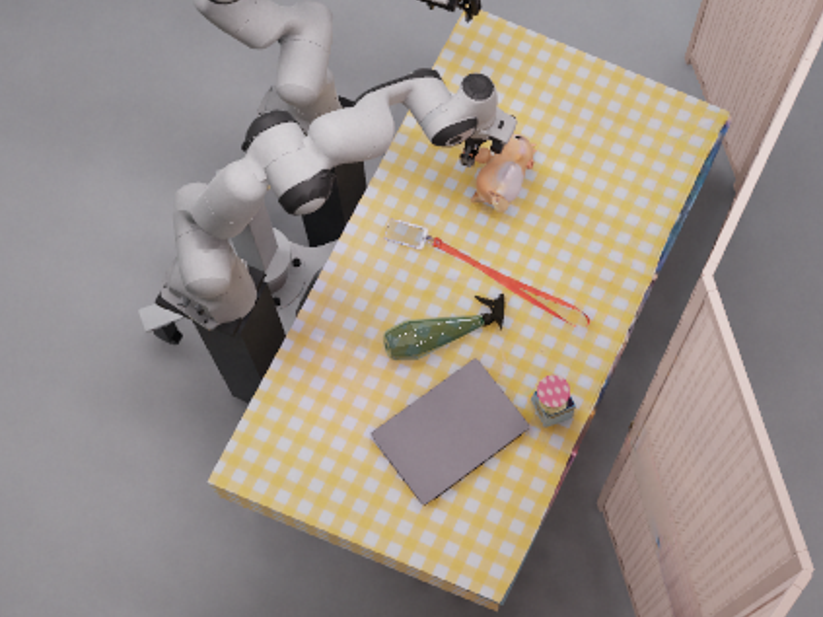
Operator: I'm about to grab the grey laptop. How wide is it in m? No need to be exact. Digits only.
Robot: 0.2
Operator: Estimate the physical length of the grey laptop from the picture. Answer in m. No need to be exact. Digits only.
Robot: 0.3
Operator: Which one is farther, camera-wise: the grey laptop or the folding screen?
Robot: grey laptop
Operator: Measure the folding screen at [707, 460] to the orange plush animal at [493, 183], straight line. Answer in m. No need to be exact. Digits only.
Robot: 1.0
